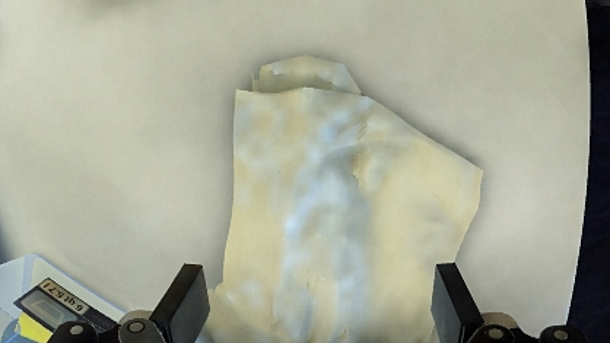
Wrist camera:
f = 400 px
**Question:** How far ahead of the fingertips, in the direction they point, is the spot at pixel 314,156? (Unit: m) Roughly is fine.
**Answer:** Approx. 0.03 metres

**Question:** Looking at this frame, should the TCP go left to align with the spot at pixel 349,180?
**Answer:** No

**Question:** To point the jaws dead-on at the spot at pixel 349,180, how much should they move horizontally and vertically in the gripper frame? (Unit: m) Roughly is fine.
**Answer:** 0.01 metres to the right, 0.03 metres up

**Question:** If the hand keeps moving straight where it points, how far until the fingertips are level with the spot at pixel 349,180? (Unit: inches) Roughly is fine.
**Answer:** Approx. 2 inches

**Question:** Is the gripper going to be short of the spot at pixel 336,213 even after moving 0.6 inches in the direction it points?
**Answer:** Yes

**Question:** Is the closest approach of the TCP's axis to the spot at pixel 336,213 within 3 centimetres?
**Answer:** Yes

